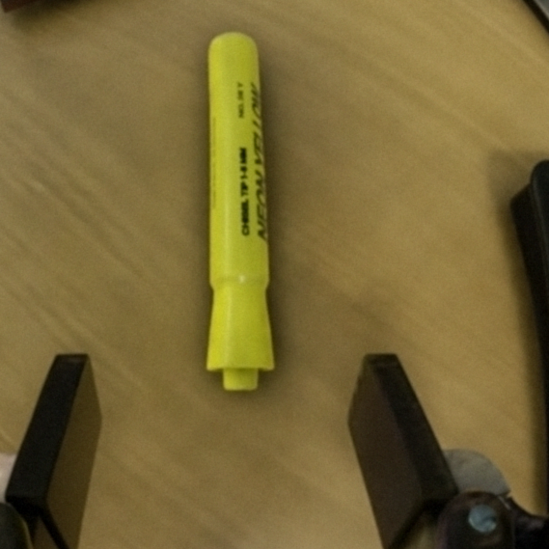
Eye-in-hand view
camera depth of pixel (x=276, y=201) = 0.155 metres
the yellow highlighter at (x=229, y=238)-pixel (x=75, y=482) closer to camera = Pixel (x=75, y=482)
spatial distance the yellow highlighter at (x=229, y=238) to pixel (x=539, y=339) = 0.117 metres
measured distance pixel (x=75, y=482) to pixel (x=276, y=201) = 0.109 metres
distance from camera to pixel (x=316, y=219) = 0.155 metres
pixel (x=425, y=336) camera distance = 0.150 metres
distance camera to pixel (x=539, y=339) = 0.151 metres
